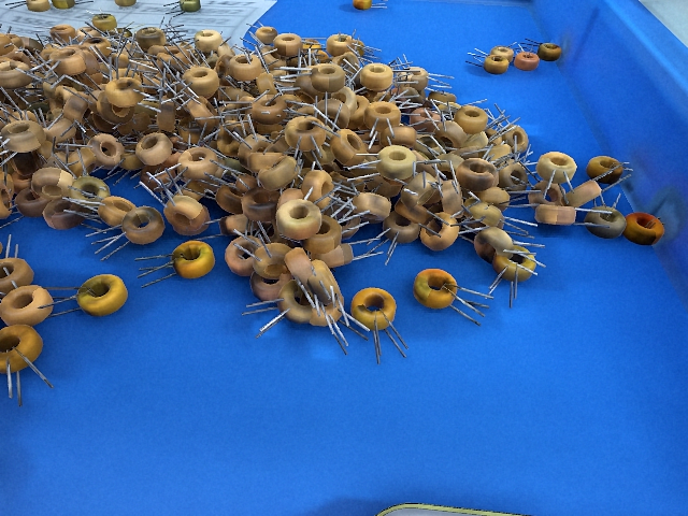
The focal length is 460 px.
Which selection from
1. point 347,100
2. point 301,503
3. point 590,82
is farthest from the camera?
point 590,82

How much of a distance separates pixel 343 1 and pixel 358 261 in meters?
0.186

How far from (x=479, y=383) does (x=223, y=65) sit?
12.0cm

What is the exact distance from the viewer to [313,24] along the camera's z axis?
219mm

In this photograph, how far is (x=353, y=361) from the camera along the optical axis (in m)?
0.095

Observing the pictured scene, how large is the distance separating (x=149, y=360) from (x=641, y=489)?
9.4 cm

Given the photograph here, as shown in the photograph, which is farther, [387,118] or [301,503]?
[387,118]

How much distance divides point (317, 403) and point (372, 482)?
0.68 inches

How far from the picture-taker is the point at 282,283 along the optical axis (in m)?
0.103

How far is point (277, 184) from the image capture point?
4.09 inches

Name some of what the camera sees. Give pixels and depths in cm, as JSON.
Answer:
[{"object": "tan toroid", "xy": [390, 167], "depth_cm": 10.8}]

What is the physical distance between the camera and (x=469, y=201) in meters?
0.114

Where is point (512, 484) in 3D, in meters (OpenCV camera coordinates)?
(0.029, 0.039, 0.079)

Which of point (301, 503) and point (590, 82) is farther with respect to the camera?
point (590, 82)

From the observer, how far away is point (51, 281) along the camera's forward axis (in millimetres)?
107

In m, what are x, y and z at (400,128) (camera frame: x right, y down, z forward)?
(0.014, -0.033, 0.118)

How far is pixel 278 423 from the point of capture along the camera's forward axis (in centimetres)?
8.6

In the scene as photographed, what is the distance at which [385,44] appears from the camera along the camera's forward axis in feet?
0.673
